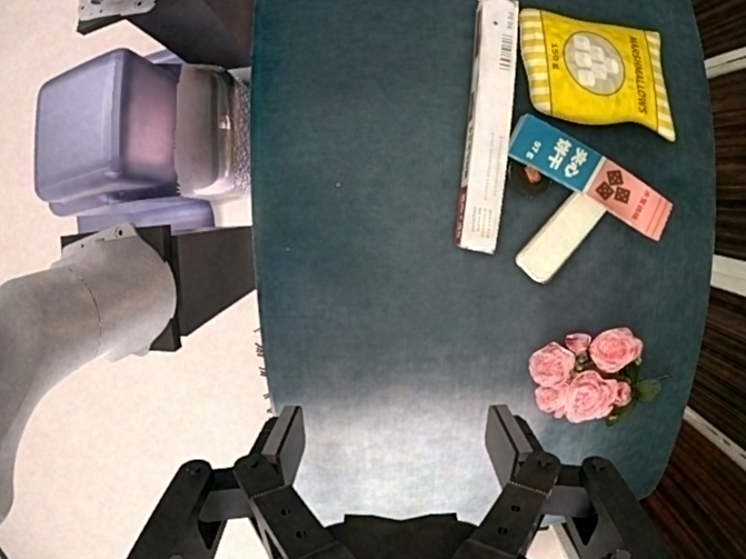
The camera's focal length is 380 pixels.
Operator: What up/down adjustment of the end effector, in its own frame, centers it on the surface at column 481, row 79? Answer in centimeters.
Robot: 24.2 centimeters up.
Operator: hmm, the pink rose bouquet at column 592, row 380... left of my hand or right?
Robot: Right.
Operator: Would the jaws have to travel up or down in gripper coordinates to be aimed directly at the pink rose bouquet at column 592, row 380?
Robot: Down.
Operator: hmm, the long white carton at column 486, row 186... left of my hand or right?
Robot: Right.
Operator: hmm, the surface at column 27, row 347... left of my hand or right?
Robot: Left.
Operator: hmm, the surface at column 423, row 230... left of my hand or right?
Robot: Right.
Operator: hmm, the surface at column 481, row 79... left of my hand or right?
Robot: Right.
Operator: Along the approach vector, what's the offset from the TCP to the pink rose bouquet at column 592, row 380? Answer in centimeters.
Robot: 22.9 centimeters.
